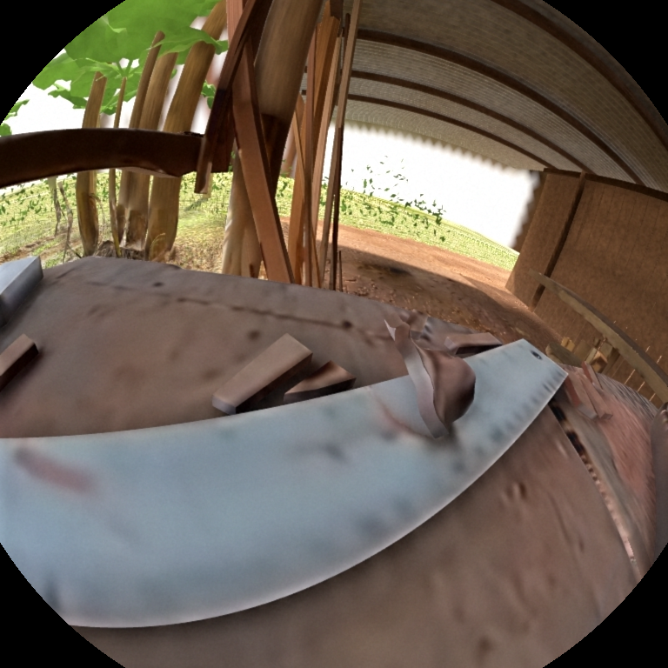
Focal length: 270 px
Quick one: depth of the spot at 337,379, in inches?
3.2 inches
Please compare the spot at 169,156 and the spot at 287,399 and say which is nearer to the camera.
the spot at 287,399
Guess how far the wood offcut @ 255,386 is from the lens. Report lengths in inches.
2.8 inches
How far is the spot at 237,408 from me, looking through this camera, in inches?
2.5 inches
Can you tell me which is farther away, the spot at 190,136 or the spot at 480,400?
the spot at 190,136
